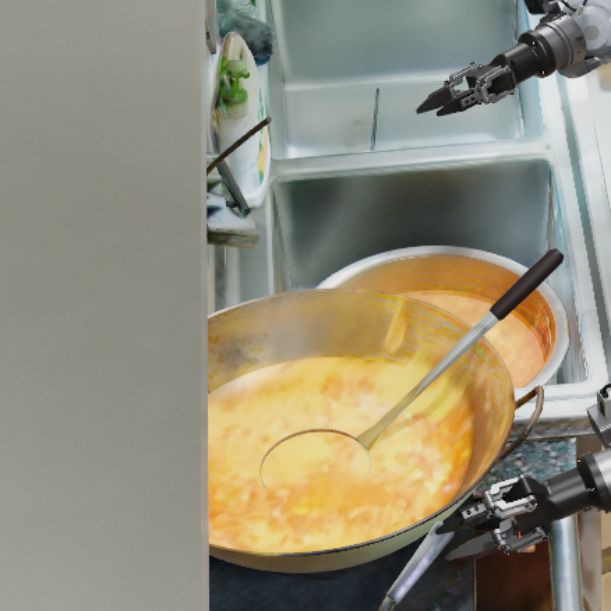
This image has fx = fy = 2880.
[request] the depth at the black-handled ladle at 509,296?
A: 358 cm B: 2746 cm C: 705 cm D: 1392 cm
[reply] A
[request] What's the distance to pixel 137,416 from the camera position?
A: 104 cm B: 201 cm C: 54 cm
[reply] B
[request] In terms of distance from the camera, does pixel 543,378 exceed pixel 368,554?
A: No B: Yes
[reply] B
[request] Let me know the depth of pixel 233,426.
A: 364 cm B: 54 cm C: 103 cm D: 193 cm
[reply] A
